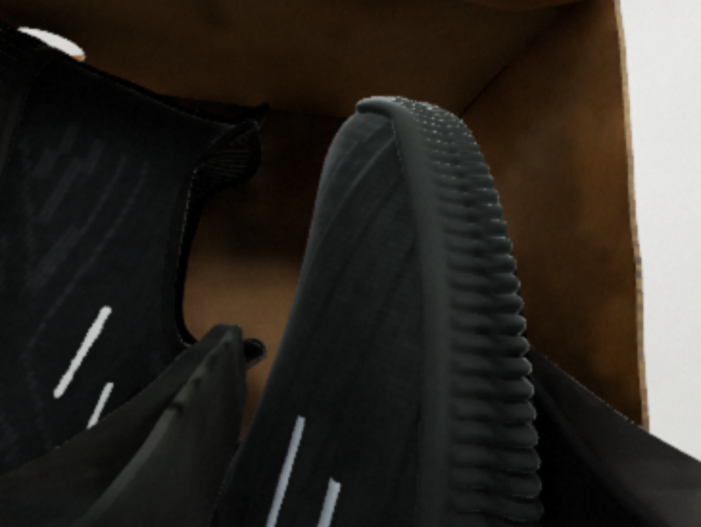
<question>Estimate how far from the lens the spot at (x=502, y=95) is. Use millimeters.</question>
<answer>180 mm.</answer>
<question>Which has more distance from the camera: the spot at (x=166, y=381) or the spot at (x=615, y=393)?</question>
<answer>The spot at (x=615, y=393).</answer>
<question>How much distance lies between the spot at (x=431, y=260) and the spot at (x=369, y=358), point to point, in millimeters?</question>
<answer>20 mm.</answer>
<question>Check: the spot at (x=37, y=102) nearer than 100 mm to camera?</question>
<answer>No.</answer>
